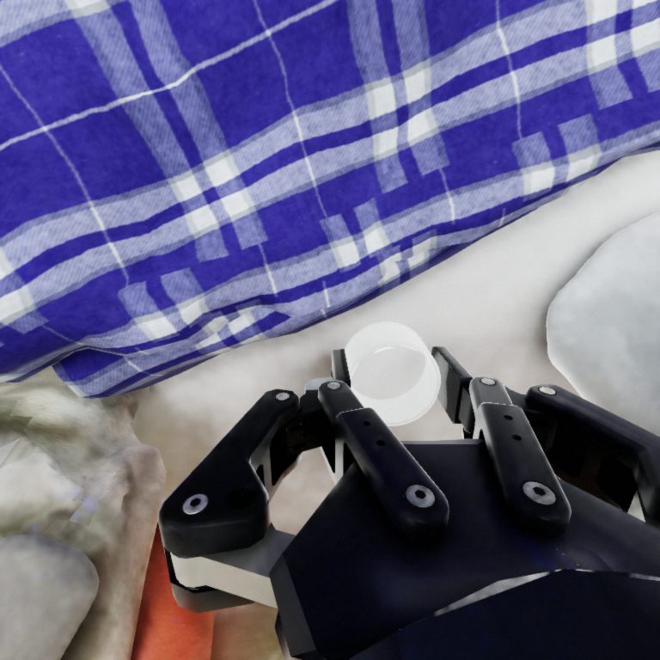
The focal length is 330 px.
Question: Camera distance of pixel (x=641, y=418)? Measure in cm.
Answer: Around 12.3 cm.

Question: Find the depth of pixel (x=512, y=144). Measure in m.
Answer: Around 0.109 m.

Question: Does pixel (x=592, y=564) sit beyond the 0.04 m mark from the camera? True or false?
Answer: true

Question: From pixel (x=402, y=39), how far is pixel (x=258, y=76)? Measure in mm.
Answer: Estimated: 46 mm.

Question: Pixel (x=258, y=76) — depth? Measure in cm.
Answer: 10.1 cm, roughly.

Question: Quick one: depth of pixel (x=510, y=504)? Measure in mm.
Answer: The depth is 69 mm.

